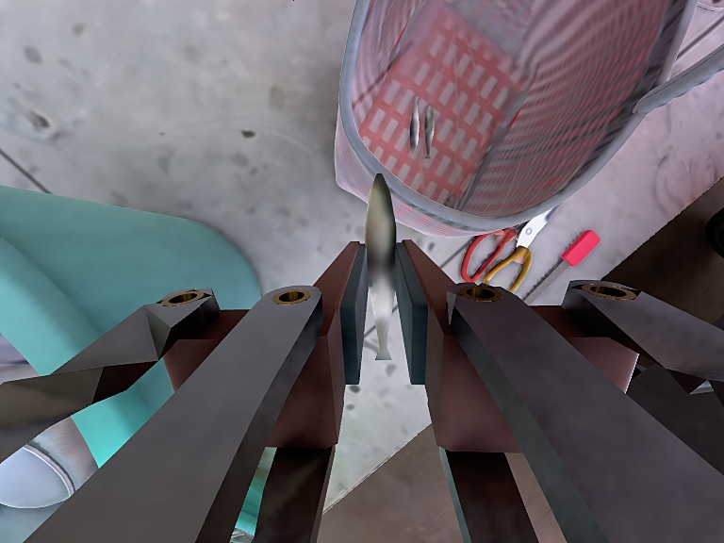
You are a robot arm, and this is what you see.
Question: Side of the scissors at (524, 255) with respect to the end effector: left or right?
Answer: Right

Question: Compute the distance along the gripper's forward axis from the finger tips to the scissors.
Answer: 11.8 inches

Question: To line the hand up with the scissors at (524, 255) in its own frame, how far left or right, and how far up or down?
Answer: Right: 8.9 inches, then down: 2.8 inches

